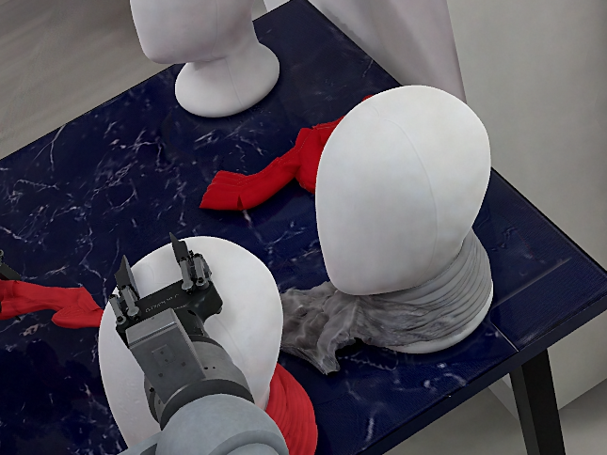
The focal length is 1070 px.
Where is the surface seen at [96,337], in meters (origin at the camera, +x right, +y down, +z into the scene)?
(-0.263, 0.141, 1.366)

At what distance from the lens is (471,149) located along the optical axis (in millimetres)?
1069

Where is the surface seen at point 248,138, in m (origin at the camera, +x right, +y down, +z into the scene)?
(-0.079, -0.128, 1.550)

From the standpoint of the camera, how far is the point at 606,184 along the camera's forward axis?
165.8 centimetres

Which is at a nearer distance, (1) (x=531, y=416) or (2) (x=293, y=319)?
(2) (x=293, y=319)

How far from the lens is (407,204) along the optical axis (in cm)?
105.3

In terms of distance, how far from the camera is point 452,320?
117.6 centimetres

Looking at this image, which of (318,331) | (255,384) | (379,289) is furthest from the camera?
(318,331)

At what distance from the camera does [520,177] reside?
61.02 inches

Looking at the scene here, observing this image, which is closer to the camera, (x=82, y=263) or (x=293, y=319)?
(x=293, y=319)

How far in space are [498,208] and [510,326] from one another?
7.31 inches

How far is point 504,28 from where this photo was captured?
1.37 metres

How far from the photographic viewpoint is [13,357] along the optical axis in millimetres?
1382

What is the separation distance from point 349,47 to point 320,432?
0.68 m

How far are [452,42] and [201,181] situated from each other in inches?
15.97

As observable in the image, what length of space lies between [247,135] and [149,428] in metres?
0.63

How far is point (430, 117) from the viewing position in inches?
41.72
